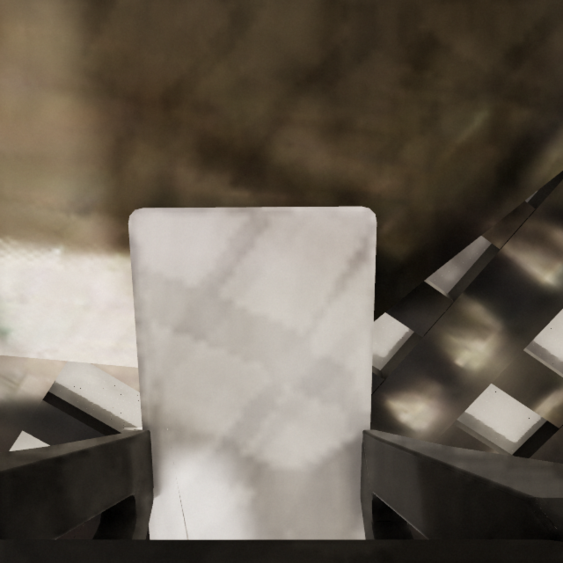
Taking depth into account, pixel <406, 508> and pixel <0, 42> are 12.6 cm apart.
Pixel <356, 18> is at a depth of 13.4 cm.
Straight-line distance, pixel <122, 446> to pixel <65, 345>: 7.4 cm.
The depth of pixel <224, 420> is 11.7 cm.
